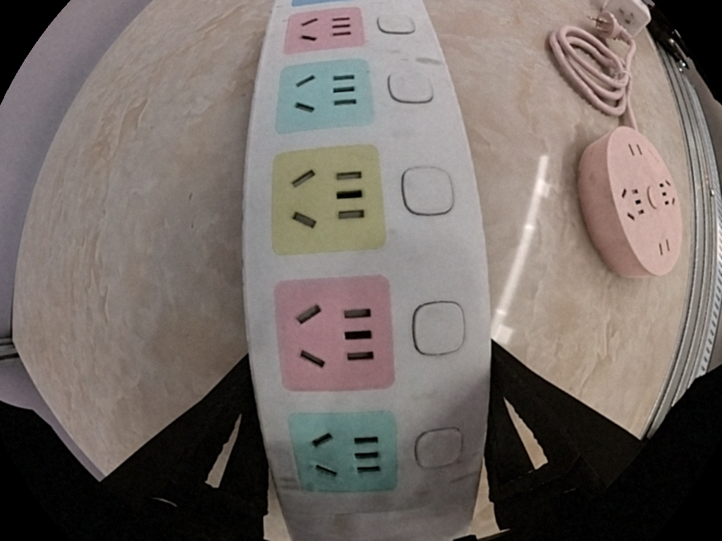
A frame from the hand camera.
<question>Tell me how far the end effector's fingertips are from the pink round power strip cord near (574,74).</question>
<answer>Something like 24 cm.</answer>
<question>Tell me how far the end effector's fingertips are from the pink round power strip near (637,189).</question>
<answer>Something like 18 cm.</answer>
